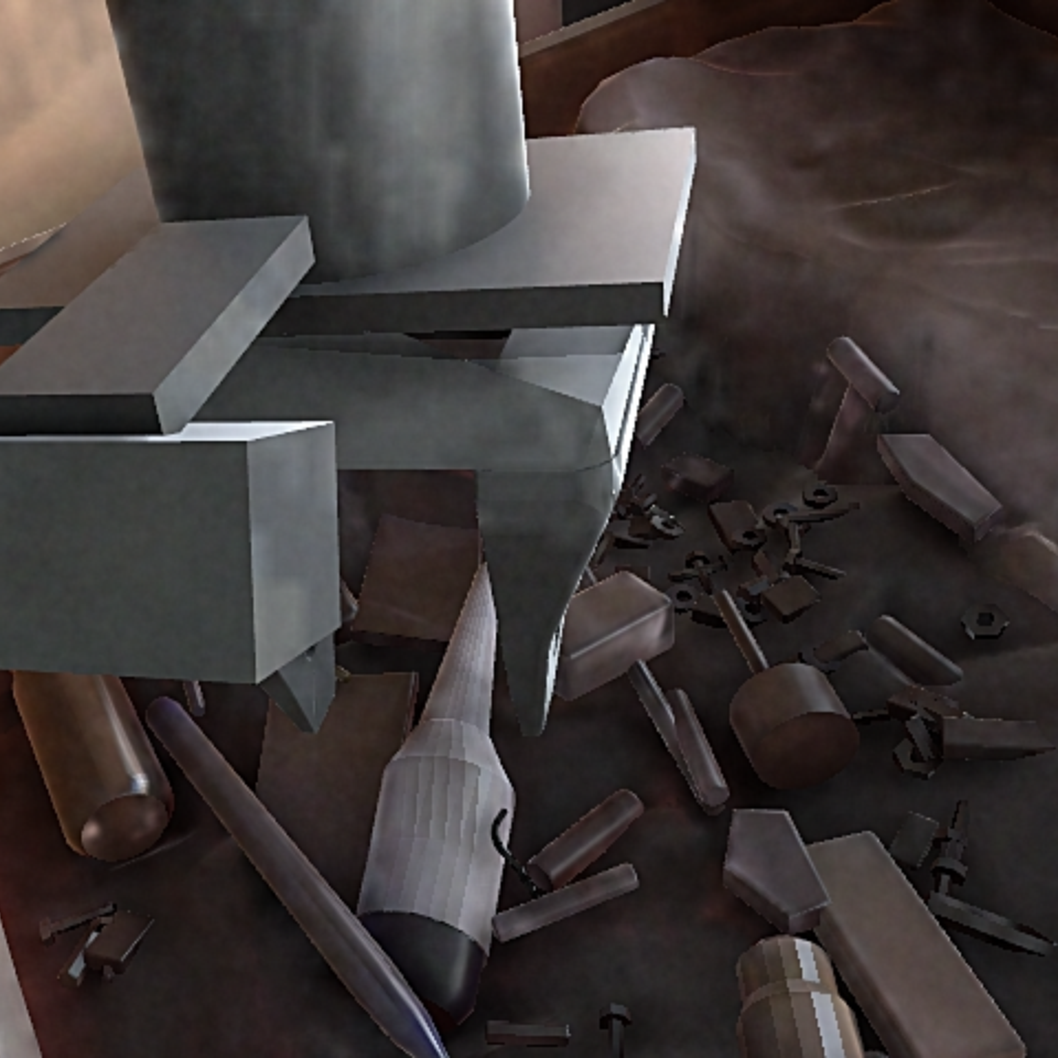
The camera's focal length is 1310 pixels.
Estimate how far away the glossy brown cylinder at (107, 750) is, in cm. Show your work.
Real size: about 2.6 cm
Edge pixels: (41, 774), (147, 736)
Apparent size = sqrt((147 - 41)^2 + (774 - 736)^2) = 113 px
Distance = focal length * real size / apparent size = 1310 * 2.6 / 113 = 30.1 cm
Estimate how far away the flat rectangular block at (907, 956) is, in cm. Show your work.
Real size: about 1.8 cm
Edge pixels: (853, 995), (943, 932)
Apparent size = sqrt((943 - 853)^2 + (995 - 932)^2) = 110 px
Distance = focal length * real size / apparent size = 1310 * 1.8 / 110 = 21.4 cm
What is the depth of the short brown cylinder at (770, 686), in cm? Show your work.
Real size: about 1.7 cm
Edge pixels: (729, 711), (805, 665)
Apparent size = sqrt((805 - 729)^2 + (711 - 665)^2) = 89 px
Distance = focal length * real size / apparent size = 1310 * 1.7 / 89 = 25.0 cm
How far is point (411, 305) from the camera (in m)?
0.174
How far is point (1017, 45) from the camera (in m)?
0.441
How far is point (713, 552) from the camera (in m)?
0.340
